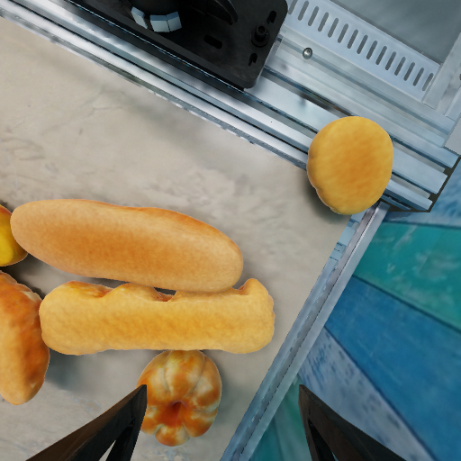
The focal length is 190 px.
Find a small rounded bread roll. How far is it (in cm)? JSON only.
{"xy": [349, 161], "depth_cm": 15.9}
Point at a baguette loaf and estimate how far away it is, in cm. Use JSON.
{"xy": [124, 255], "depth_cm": 15.9}
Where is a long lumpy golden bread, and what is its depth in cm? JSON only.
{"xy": [99, 322], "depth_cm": 17.3}
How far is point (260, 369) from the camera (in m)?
0.225
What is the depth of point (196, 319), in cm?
17.8
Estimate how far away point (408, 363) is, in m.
0.168
